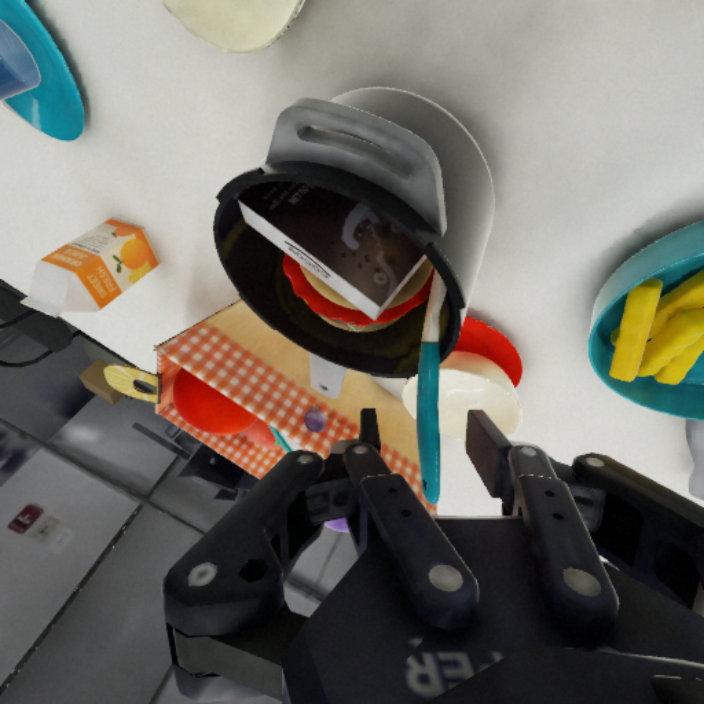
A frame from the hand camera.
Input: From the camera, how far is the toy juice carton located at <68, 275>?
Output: ~27.9 cm
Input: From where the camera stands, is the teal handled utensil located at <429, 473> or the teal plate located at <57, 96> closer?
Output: the teal handled utensil
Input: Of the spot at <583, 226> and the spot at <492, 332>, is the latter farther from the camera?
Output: yes
